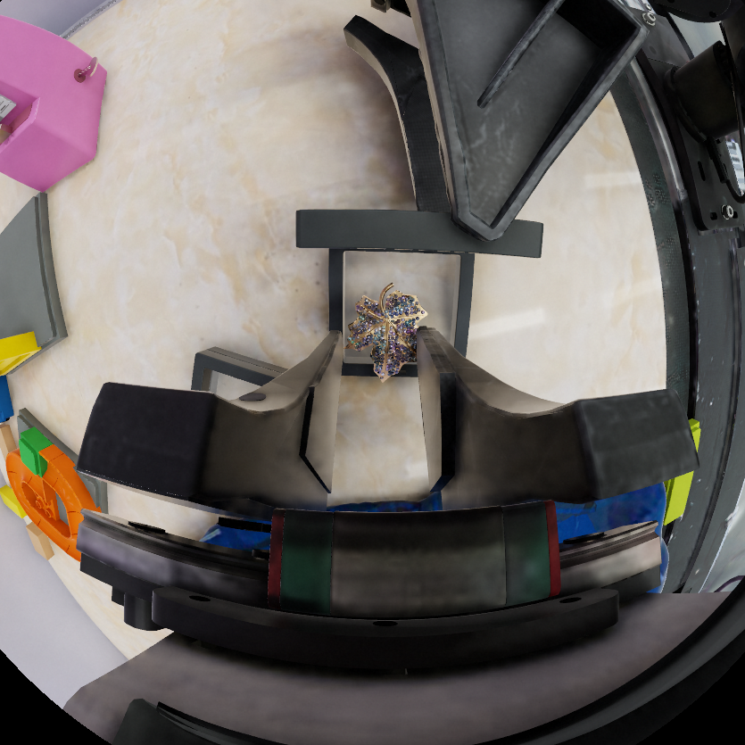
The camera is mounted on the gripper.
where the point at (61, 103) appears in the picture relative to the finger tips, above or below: above
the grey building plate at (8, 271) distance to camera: 17.2 cm
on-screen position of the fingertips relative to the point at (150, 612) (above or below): above
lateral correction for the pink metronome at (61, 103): left
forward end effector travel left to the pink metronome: 11.4 cm
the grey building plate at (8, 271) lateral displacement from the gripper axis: left: 32.6 cm
